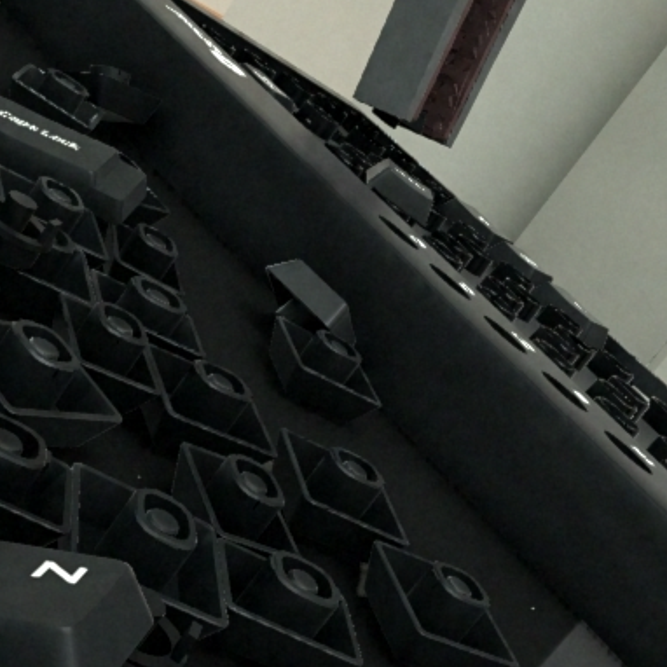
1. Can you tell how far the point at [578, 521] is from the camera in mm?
203 mm
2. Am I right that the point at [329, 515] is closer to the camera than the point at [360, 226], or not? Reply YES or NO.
YES
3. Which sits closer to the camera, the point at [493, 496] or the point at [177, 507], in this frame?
the point at [177, 507]
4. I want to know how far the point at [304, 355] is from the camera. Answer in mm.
209 mm
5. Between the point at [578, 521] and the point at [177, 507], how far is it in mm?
95 mm
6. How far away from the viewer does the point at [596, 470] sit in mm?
203 mm
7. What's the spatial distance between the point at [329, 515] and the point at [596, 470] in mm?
62 mm
